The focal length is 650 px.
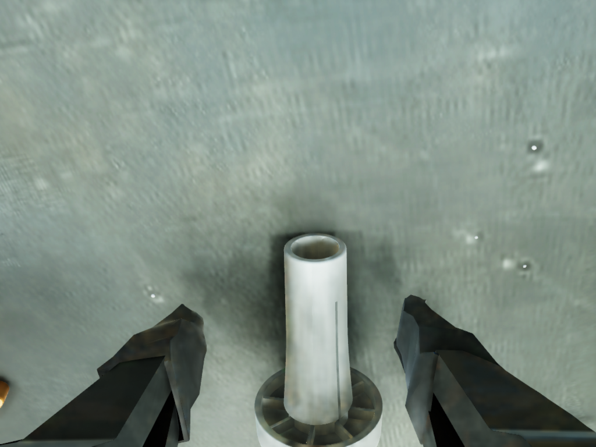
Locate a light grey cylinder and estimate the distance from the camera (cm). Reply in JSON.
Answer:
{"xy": [316, 319], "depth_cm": 14.5}

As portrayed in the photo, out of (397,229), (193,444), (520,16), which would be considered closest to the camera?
(520,16)

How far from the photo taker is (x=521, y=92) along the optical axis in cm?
12.9

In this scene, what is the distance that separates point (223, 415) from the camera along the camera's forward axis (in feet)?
0.643

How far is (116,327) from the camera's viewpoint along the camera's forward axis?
6.73 inches

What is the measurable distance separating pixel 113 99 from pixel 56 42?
0.049 ft

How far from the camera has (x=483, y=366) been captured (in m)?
0.123

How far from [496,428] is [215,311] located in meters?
0.085

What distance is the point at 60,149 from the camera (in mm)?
136

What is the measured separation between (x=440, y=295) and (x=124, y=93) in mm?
91

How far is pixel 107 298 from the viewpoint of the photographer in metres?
0.164

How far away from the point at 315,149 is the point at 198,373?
5.9 cm

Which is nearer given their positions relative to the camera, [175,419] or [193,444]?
[175,419]

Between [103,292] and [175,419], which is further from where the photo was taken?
[103,292]

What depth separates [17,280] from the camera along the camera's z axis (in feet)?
0.525

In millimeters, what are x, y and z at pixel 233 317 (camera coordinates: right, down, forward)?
(-17, 25, 169)

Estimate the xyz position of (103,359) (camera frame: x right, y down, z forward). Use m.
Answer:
(-0.054, 0.038, 0.179)

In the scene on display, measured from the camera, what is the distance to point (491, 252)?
15.6 centimetres
